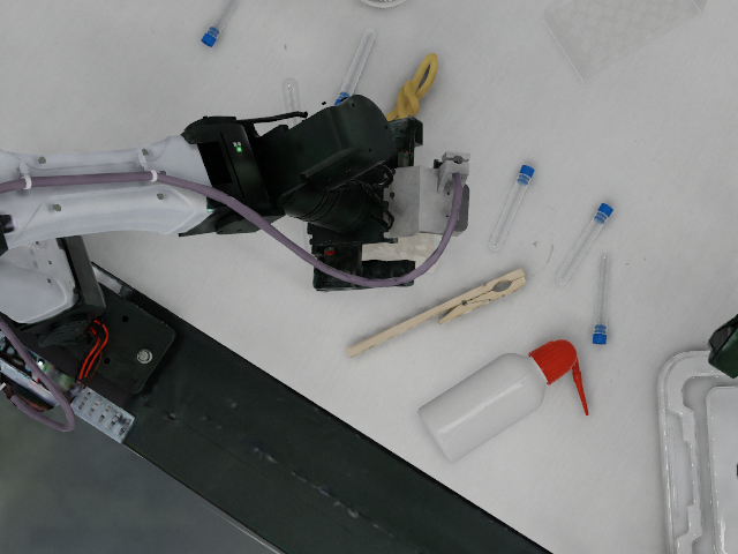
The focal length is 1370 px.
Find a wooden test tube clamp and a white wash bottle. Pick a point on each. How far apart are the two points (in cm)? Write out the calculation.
Wooden test tube clamp: at (477, 298), depth ≈ 126.1 cm
White wash bottle: at (496, 409), depth ≈ 120.1 cm
Gap in the image plane ≈ 9.6 cm
Depth gap = 126.1 − 120.1 = 6.0 cm
Distance = √(gap in the image plane² + depth gap²) = √(9.6² + 6.0²) = 11.3 cm
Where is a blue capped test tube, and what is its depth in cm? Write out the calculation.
Position in the image: (513, 199)
Edges: (493, 250), (525, 174)
Size in pixels = √((525 − 493)² + (250 − 174)²) = 82 px
Real size ≈ 7.7 cm
Depth = focal length × real size / size in pixels = 1370 × 7.7 / 82 = 128.6 cm
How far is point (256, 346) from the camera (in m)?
1.280
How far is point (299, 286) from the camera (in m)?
1.287
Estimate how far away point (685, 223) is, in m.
1.274
